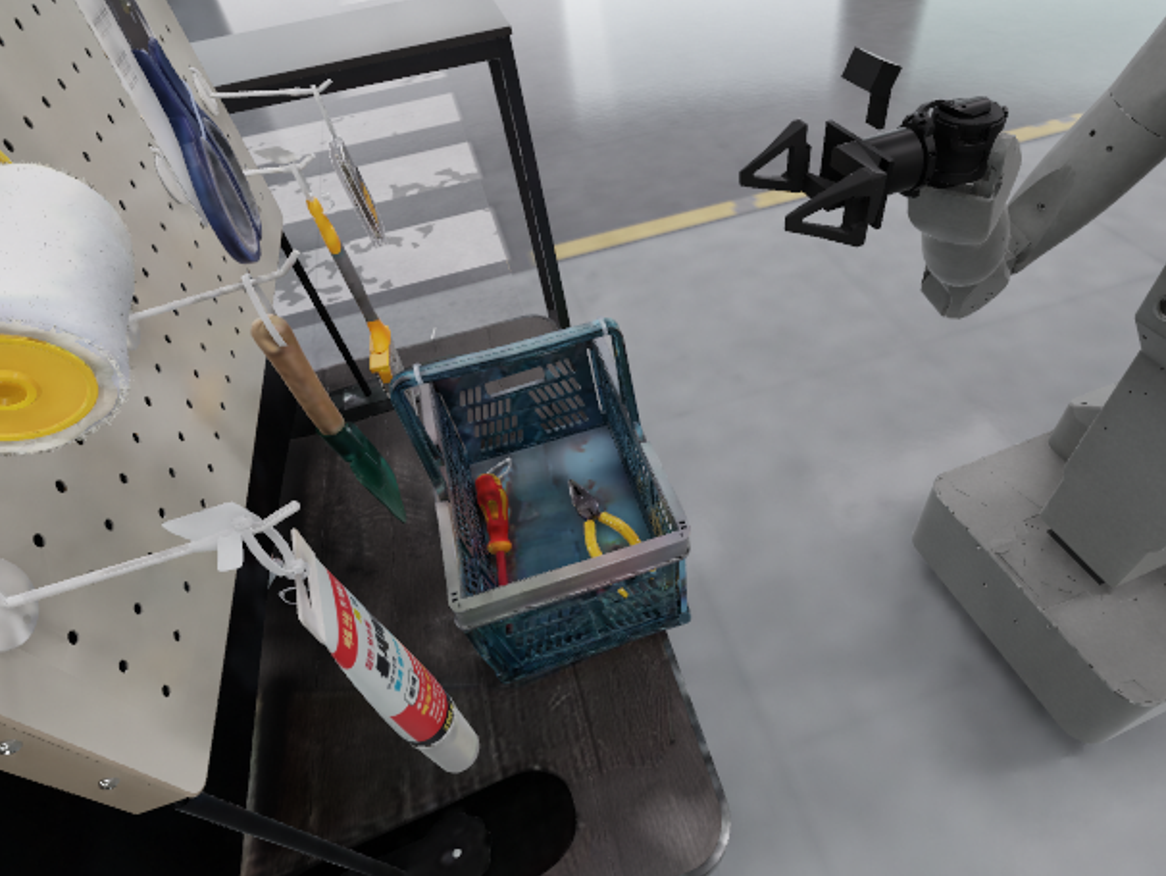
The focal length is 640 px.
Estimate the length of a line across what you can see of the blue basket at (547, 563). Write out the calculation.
Physical span ≈ 19.9 cm
Edges: (439, 530), (663, 466)
Span in pixels = √((663 − 439)² + (530 − 466)²) = 233 px
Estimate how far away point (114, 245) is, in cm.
17.7
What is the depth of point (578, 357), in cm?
71.8
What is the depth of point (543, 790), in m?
0.54
